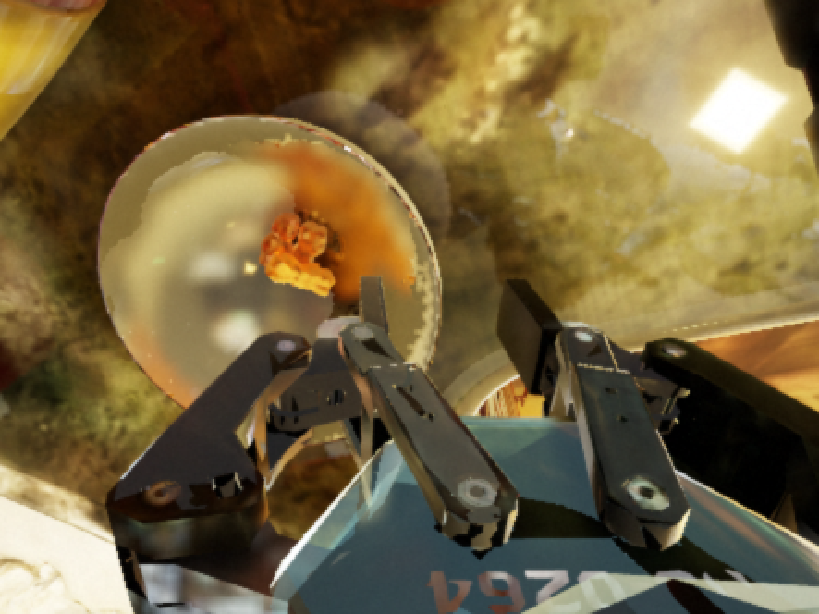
1. What's the fingertip-to-target distance if the target is the orange gummy sweet near x=315, y=282? [millimetres]
61
2. Which way is the flat rectangular sheet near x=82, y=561, left or right of the gripper jaws?
left
3. fingertips—the gummy sweet near x=280, y=237 distance? [millimetres]
76
4. distance gripper fingertips→the surface at x=104, y=583? [millimetres]
348
5. how much do we translate the arm in the plane perpendicular to the gripper's axis to target the surface at x=311, y=191
[millimetres] Use signs: + is right and up.
(-45, 26)
6. If I want the jaws centered on the flat rectangular sheet vertically in the wrist view, how far up or down do I go? [millimetres] Positive means up.
-246
7. Tell me whether the jaws would still fall short of the flat rectangular sheet once pushed 70 millimetres along their axis. Write 1 for yes and 0 for no.
1
